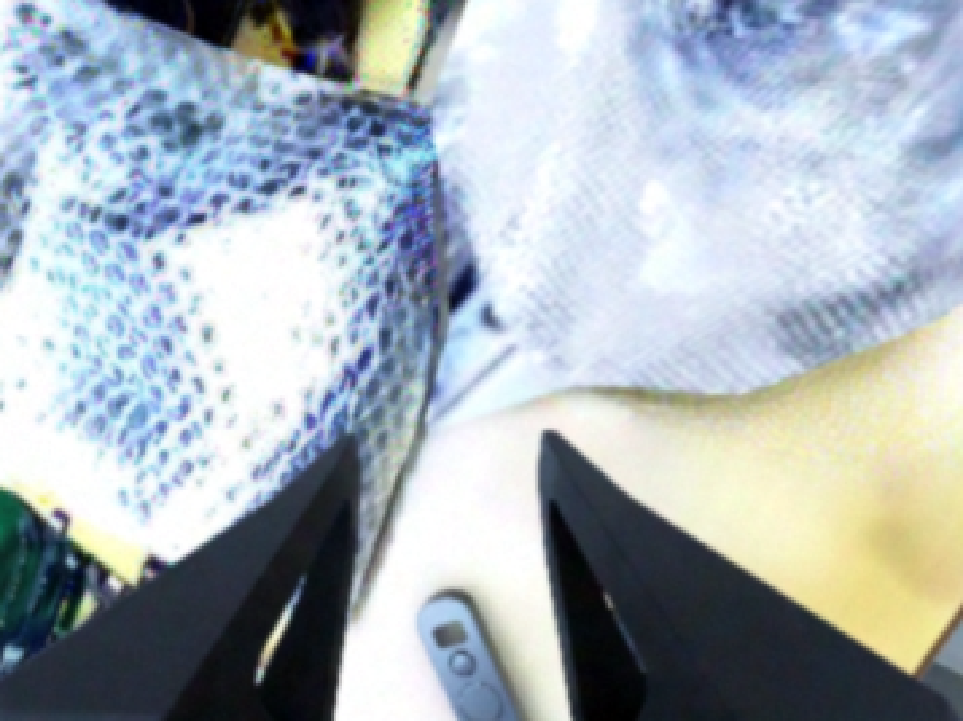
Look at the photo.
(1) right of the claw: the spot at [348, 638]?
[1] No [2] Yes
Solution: [1]
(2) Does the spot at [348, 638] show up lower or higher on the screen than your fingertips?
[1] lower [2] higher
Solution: [1]
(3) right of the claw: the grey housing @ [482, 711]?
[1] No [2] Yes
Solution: [2]
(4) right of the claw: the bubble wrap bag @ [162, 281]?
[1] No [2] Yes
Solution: [1]
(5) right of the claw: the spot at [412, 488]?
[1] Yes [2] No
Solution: [2]
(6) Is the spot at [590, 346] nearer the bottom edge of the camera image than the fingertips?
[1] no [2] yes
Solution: [1]
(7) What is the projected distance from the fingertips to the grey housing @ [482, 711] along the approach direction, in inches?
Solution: 0.5 in
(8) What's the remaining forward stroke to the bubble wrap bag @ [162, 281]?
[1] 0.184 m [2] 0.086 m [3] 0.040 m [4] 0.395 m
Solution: [2]
